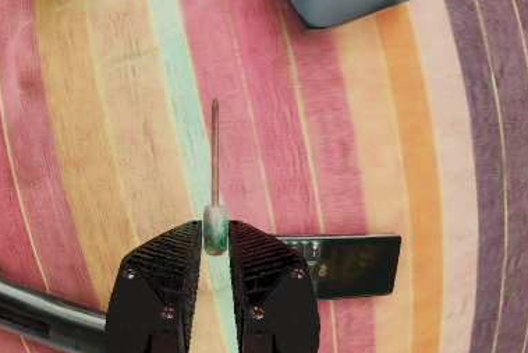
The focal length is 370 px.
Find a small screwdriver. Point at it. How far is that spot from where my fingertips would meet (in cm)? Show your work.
Where the fingertips would meet: pixel (215, 227), depth: about 17.8 cm
Small screwdriver: pixel (213, 215), depth: about 17.1 cm
Ahead = object depth - fingertip depth = 17.1 - 17.8 = -0.7 cm
Right of the fingertips: about -0.1 cm
Down from the fingertips: about -0.7 cm
Distance = sqrt(ahead^2 + right^2 + down^2) = sqrt((-0.7)^2 + (-0.1)^2 + (-0.7)^2) = 1.0 cm
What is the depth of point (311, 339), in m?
0.096
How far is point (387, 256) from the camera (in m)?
0.267
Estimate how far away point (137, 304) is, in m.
0.110
